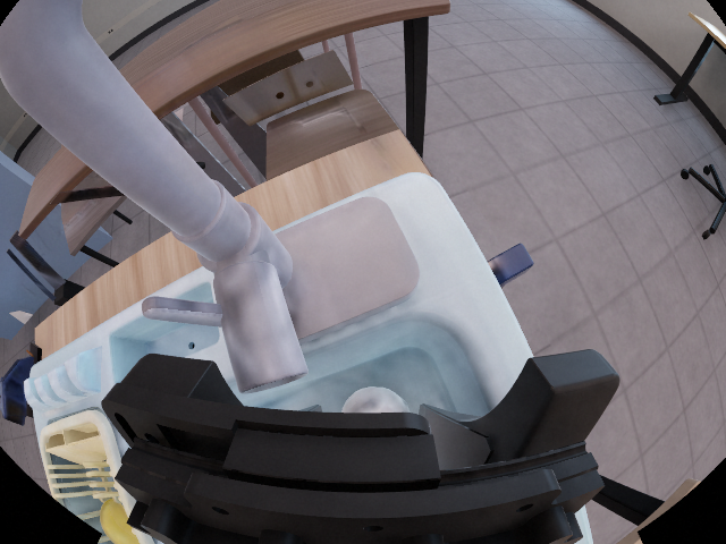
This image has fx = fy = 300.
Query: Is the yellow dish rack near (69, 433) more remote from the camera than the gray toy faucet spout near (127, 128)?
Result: yep
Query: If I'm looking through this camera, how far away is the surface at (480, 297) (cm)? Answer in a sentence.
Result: Measured from the camera, the surface at (480, 297) is 13.0 centimetres away.
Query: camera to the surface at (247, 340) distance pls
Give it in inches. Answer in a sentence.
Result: The z-distance from the camera to the surface at (247, 340) is 3.2 inches.
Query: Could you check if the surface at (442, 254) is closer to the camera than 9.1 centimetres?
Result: nope
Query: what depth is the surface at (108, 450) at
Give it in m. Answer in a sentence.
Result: The surface at (108, 450) has a depth from the camera of 0.114 metres.
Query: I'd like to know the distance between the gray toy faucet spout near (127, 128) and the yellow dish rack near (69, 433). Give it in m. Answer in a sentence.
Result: The real-world distance between the gray toy faucet spout near (127, 128) and the yellow dish rack near (69, 433) is approximately 0.245 metres.
